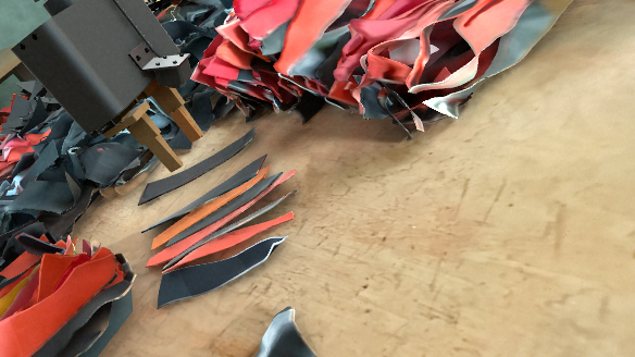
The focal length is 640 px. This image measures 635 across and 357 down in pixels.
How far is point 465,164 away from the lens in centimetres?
54.0

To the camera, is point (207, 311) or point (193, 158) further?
point (193, 158)

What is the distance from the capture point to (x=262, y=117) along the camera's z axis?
832mm

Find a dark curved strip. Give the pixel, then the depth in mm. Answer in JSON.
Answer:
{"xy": [190, 287], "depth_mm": 600}

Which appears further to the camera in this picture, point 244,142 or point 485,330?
point 244,142

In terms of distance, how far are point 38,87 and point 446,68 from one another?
110.6 cm

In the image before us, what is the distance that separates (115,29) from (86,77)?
0.221 ft

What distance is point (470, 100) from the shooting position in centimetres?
60.9

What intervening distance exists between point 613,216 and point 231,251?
13.54 inches

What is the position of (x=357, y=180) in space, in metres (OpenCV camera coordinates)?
(0.037, 0.001, 0.606)

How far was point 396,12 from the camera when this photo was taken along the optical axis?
689mm

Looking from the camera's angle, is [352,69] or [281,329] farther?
[352,69]

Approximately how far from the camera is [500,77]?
0.612 m

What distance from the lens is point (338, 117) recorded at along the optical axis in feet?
2.368

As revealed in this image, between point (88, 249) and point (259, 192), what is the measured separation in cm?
21.9

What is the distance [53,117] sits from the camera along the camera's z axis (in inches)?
45.90

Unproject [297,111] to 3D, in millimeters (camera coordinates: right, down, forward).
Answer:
(-24, -80, 766)

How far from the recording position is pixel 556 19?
0.612 metres
